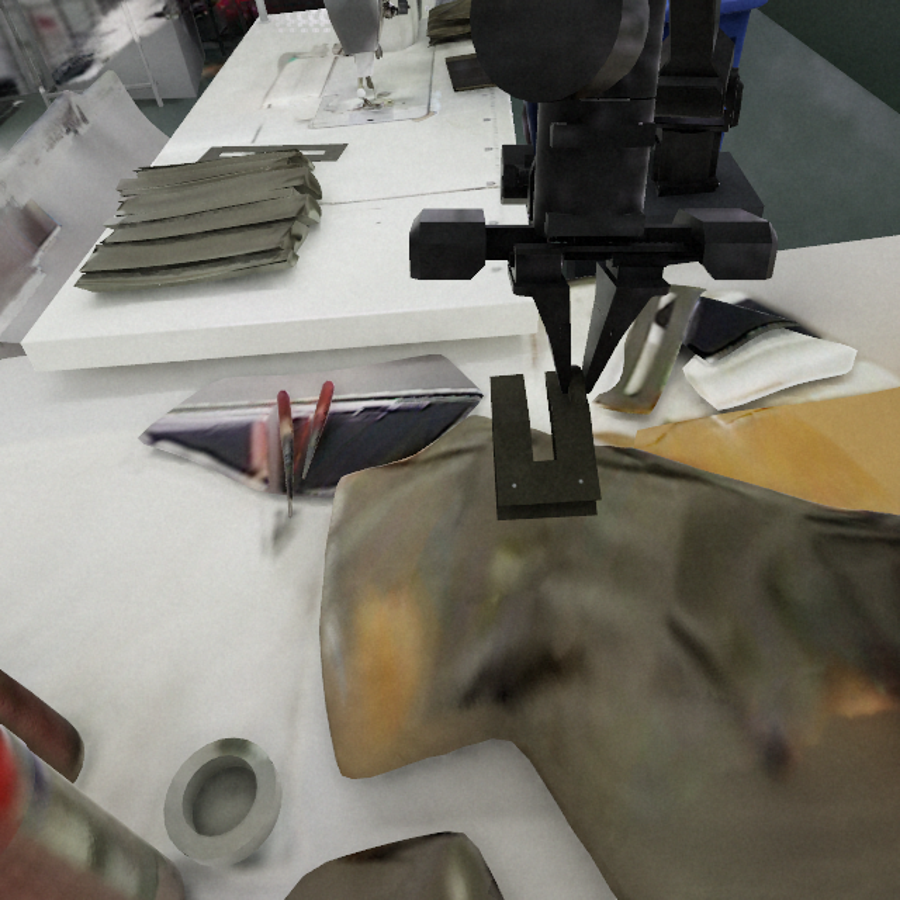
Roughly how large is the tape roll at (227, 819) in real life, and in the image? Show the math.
Actual span ≈ 6.7 cm
Edges: (183, 762), (262, 842)
Apparent span = √((262 − 183)² + (842 − 762)²) = 112 px
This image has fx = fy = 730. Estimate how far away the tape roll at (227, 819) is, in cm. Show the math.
Depth = focal length × actual span ÷ apparent span = 730 × 6.7 ÷ 112 = 43.7 cm
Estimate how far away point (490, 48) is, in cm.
27.4
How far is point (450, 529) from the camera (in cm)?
50.0
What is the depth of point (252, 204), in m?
0.80
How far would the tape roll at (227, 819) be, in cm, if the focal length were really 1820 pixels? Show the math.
Depth = focal length × actual span ÷ apparent span = 1820 × 6.7 ÷ 112 = 108.9 cm
